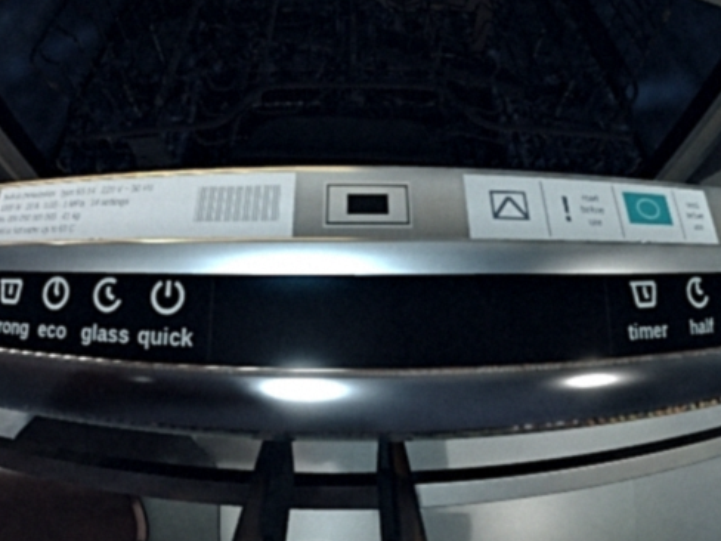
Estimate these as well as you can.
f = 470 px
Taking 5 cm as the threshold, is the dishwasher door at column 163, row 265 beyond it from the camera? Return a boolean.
true

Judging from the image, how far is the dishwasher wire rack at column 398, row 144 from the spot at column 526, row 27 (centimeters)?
About 40.6 cm, straight-line.

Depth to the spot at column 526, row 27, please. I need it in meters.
0.612 m, roughly.

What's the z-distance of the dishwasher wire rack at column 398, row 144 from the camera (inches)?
The depth is 15.4 in.

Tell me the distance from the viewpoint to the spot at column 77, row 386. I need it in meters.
0.107 m or so.

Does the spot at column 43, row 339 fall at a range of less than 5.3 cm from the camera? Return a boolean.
false

